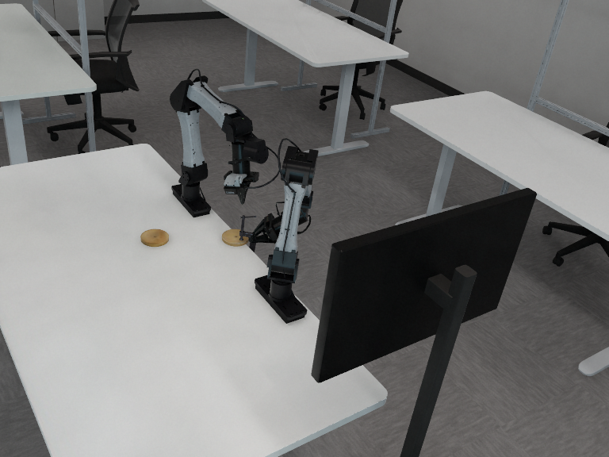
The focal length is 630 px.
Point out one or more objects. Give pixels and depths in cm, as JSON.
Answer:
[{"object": "light wooden disc", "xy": [156, 235], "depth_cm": 208.4}]

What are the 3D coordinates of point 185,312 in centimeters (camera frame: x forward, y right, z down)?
(179.4, -33.9, 24.0)

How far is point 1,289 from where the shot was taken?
1.794 meters

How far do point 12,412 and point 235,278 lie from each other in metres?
1.065

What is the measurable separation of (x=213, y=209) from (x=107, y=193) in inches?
54.09

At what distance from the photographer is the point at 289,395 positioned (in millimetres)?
1578

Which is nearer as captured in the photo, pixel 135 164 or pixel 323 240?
pixel 135 164

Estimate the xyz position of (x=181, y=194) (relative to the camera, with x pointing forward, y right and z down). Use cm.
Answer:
(226.8, -44.0, -12.1)

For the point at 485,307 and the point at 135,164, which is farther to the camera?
the point at 135,164

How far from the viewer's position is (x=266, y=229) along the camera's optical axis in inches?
80.92

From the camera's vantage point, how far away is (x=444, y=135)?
309.4 cm

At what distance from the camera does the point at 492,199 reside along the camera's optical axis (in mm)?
1331

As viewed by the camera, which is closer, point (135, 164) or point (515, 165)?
point (135, 164)

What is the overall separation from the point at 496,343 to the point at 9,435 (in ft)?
6.768

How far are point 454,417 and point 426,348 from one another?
392 mm

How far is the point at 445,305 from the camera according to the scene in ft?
4.204

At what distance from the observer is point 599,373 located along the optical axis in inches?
111.62

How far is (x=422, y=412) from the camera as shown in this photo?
1429 mm
